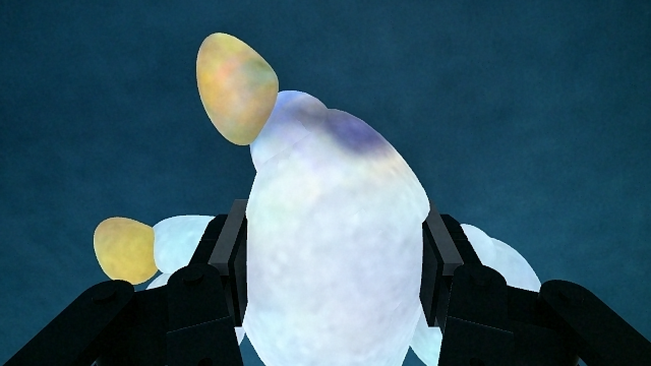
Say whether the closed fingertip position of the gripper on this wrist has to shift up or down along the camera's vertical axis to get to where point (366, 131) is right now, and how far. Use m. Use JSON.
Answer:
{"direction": "up", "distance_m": 0.032}

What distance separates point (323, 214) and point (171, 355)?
5.2 cm

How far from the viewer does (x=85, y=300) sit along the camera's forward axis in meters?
0.090

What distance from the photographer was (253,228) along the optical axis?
118mm

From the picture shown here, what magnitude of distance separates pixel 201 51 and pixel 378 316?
0.295ft

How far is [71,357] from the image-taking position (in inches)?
3.00

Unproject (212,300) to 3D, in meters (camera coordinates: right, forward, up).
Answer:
(-0.025, 0.090, -0.026)

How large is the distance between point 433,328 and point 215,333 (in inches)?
3.40

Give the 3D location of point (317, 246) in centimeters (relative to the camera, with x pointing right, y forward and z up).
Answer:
(-0.2, 10.9, -1.7)

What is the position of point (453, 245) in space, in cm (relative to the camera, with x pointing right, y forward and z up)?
(3.5, 11.0, -1.7)

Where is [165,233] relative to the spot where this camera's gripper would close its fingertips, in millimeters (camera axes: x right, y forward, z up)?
(-63, 14, -3)

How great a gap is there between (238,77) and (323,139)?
0.029 meters

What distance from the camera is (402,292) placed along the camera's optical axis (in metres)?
0.117

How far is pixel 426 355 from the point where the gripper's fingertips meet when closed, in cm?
5.6

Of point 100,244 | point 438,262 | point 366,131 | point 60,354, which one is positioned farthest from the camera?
point 100,244

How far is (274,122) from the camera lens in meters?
0.121

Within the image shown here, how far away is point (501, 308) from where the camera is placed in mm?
87

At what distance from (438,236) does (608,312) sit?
1.64 inches

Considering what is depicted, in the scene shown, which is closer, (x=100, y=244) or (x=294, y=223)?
(x=294, y=223)

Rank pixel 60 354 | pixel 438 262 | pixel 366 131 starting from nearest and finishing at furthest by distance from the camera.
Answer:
pixel 60 354
pixel 438 262
pixel 366 131

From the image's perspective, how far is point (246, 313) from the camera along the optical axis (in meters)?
0.125

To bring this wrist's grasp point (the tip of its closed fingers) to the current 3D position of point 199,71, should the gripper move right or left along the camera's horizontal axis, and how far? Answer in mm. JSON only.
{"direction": "left", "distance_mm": 38}

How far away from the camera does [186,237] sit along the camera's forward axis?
147mm

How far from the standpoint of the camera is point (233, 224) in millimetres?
120

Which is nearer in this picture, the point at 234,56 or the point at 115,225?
the point at 234,56
